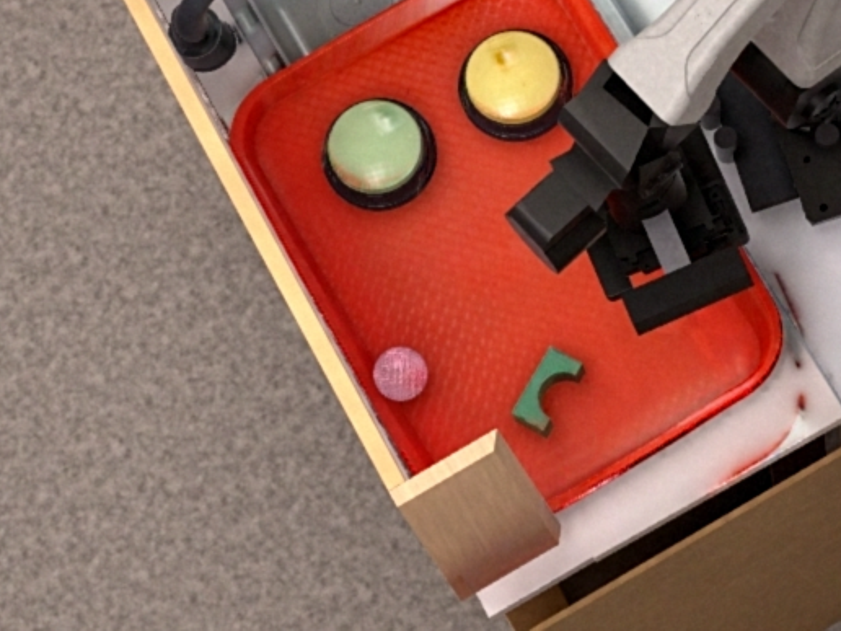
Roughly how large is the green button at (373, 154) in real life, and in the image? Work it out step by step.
Actual span ≈ 9.0 cm
Edges: (321, 154), (436, 154)
Span in the image = 436 − 321 = 115 px
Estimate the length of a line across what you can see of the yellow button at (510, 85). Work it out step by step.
Actual span ≈ 9.0 cm
Edges: (457, 85), (573, 85)
Span in the image = 573 − 457 = 116 px
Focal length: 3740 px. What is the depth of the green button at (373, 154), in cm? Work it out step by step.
Depth = focal length × actual span / span in the image = 3740 × 9.0 / 115 = 292.7 cm
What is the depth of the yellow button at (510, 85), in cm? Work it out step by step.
Depth = focal length × actual span / span in the image = 3740 × 9.0 / 116 = 290.2 cm
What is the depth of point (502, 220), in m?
2.868
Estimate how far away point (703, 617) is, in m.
3.105
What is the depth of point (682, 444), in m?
2.808
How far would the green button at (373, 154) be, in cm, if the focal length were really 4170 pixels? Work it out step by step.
Depth = focal length × actual span / span in the image = 4170 × 9.0 / 115 = 326.3 cm
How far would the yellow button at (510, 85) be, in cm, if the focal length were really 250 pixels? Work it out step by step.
Depth = focal length × actual span / span in the image = 250 × 9.0 / 116 = 19.4 cm
